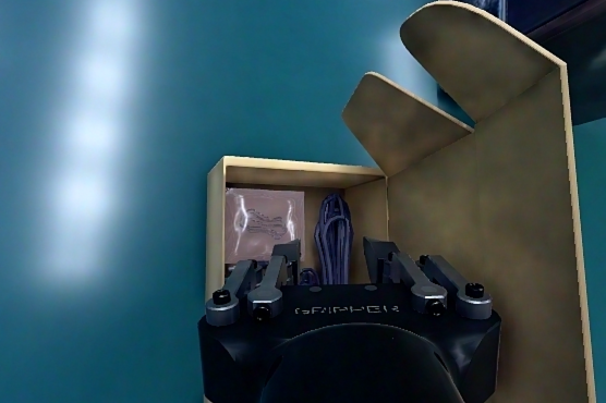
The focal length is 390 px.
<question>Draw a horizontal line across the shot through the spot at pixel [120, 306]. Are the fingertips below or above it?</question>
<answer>above</answer>
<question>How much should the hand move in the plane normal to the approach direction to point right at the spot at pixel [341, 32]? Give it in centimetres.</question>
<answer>right 1.1 centimeters, up 13.9 centimeters</answer>
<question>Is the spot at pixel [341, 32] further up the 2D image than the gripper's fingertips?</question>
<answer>yes</answer>
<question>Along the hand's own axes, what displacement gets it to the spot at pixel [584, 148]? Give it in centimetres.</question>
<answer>right 27.6 centimeters, up 4.2 centimeters, forward 18.5 centimeters</answer>
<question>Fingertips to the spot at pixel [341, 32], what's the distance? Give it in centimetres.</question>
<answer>16.9 centimeters</answer>
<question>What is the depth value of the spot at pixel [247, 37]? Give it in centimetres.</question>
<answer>27.0 centimeters</answer>
